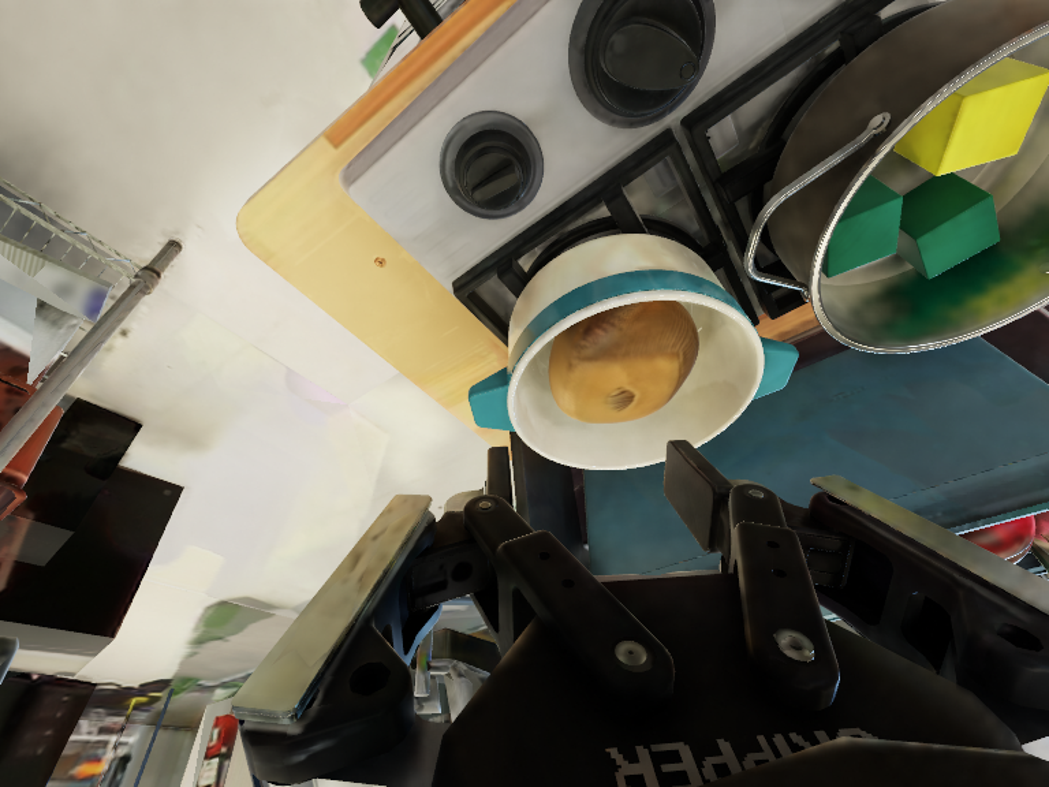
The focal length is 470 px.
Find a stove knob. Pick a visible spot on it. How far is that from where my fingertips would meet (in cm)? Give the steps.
Where the fingertips would meet: pixel (586, 459), depth ≈ 17.3 cm
Stove knob: pixel (506, 178), depth ≈ 21.0 cm
Forward = object depth - fingertip depth = 21.0 - 17.3 = 3.7 cm
Right of the fingertips ≈ -3.1 cm
Down from the fingertips ≈ -12.0 cm
Straight-line distance = √(forward² + right² + down²) = √(3.7² + (-3.1)² + (-12.0)²) = 12.9 cm
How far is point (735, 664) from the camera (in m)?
0.08
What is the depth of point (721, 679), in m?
0.07
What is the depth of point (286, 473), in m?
1.40
